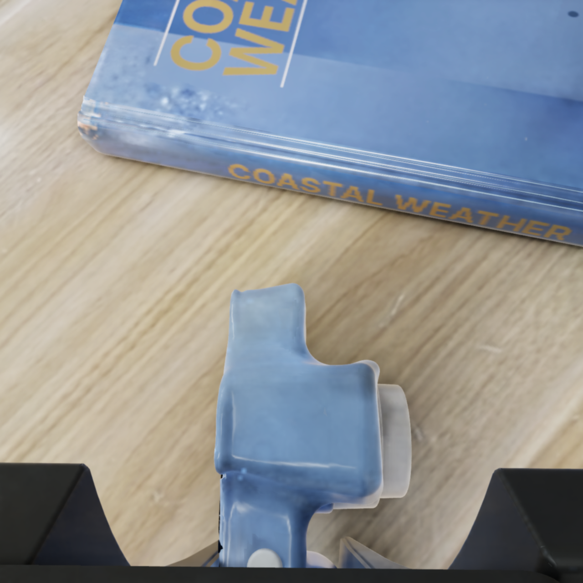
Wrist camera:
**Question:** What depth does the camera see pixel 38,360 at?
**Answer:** Approximately 20.3 centimetres

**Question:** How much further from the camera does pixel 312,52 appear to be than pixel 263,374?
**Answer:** Approximately 9.2 centimetres

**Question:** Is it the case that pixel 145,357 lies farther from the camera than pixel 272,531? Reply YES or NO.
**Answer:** YES

